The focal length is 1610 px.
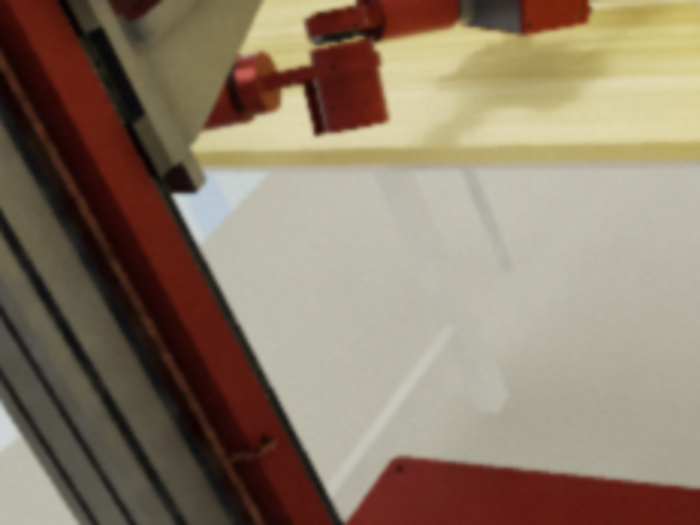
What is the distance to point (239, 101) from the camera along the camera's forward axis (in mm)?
1343

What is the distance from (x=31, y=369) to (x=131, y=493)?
0.356ft

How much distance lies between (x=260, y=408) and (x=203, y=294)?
10.0 cm

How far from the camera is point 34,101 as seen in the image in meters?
1.010

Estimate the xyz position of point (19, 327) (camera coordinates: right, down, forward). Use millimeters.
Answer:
(-204, 40, 1027)

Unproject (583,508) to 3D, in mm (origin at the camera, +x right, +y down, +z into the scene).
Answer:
(240, 253, 1645)

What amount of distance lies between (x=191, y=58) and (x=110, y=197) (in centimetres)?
11.8

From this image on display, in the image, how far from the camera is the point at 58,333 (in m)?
1.037

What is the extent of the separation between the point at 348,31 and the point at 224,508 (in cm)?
39.5

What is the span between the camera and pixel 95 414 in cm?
106.1

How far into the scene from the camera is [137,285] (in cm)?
107.9

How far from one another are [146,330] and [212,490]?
0.132 m

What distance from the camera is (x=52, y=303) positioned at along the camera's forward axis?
103.7 cm

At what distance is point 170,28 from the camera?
3.513 ft

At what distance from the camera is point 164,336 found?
1101mm

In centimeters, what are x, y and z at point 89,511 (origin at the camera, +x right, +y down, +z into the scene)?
(-18.0, 17.3, 114.5)

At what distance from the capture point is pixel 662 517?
158.9 centimetres
